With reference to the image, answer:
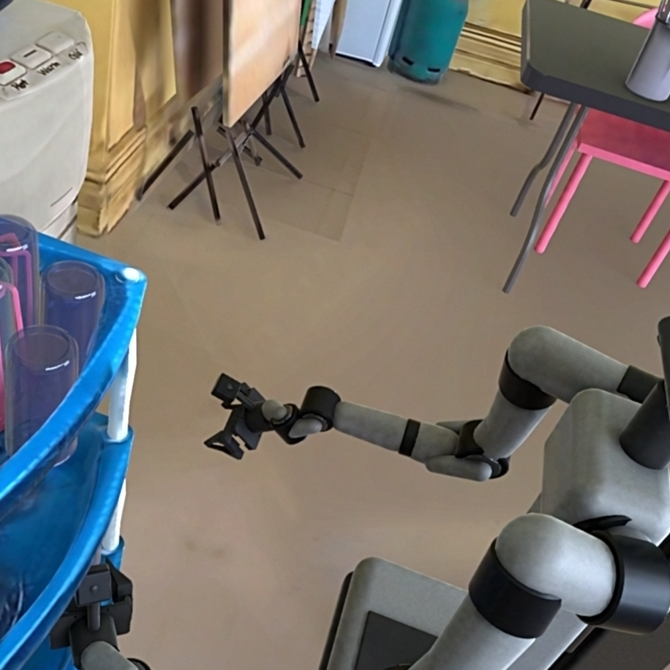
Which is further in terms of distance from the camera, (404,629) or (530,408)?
(404,629)

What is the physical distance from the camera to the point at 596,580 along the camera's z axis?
77.2 centimetres

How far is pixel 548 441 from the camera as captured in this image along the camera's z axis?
1026 millimetres

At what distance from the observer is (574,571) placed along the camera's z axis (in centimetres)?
76.2

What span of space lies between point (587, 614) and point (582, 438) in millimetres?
204

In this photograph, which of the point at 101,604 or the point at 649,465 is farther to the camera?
the point at 101,604

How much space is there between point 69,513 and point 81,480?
50mm

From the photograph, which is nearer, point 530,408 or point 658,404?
point 658,404

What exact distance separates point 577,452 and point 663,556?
14.4 centimetres

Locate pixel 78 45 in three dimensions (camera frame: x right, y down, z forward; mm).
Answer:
(-331, -374, 993)

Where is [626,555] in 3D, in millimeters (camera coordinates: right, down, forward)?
(290, 220, 790)

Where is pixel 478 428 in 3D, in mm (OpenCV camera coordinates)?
(229, 150, 1260)

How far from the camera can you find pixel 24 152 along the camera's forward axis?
0.92 meters

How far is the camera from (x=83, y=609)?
98.1cm

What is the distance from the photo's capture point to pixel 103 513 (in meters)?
0.90

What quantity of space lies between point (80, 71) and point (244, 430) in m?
0.68

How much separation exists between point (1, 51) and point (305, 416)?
0.72 m

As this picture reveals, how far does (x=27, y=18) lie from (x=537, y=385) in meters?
0.83

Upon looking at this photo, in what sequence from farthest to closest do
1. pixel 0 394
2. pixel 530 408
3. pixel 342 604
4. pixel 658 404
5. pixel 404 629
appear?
pixel 342 604 → pixel 404 629 → pixel 530 408 → pixel 658 404 → pixel 0 394

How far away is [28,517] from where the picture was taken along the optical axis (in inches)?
37.47

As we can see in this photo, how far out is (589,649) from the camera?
107.7 centimetres

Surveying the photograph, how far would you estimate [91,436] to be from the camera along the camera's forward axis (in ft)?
3.26

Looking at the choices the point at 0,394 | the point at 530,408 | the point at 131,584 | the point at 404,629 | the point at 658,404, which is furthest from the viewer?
the point at 404,629
